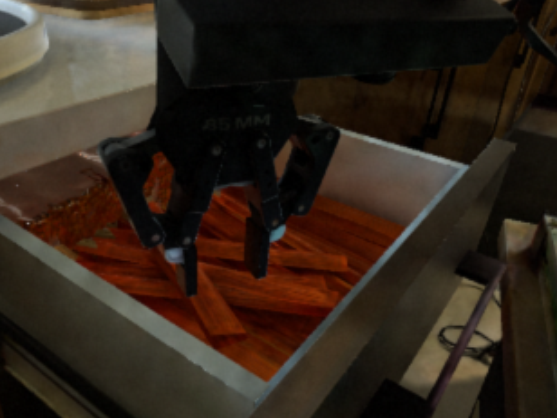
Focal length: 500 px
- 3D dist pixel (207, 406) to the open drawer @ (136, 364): 2.1 inches
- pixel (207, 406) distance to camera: 10.0 inches
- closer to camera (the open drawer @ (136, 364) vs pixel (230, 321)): the open drawer @ (136, 364)
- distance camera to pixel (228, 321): 12.9 inches
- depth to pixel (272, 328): 14.6 inches
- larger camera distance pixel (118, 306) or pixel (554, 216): pixel (554, 216)
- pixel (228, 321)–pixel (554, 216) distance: 13.1 inches
